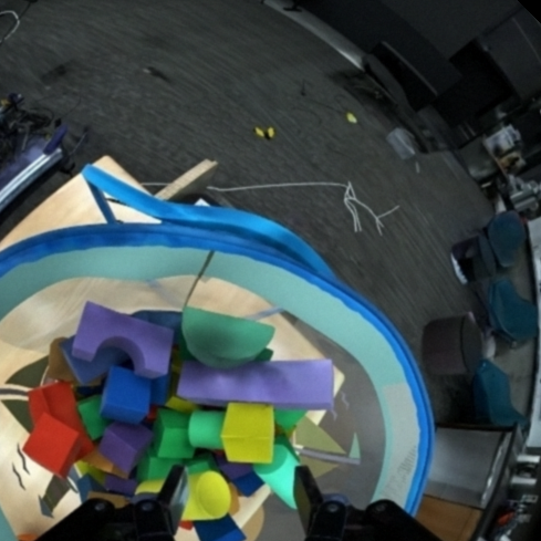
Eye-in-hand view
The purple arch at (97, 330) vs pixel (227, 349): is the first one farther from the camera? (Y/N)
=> N
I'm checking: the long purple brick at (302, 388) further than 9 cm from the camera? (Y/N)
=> Y
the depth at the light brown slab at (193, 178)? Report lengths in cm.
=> 88.1 cm or so.
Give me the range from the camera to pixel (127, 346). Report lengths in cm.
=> The depth is 19.0 cm.
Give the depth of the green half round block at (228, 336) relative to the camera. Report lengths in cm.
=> Approximately 20.4 cm.
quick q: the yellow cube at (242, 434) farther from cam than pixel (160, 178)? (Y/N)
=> N
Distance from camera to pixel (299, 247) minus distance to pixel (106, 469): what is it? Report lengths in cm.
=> Depth difference is -2.8 cm.
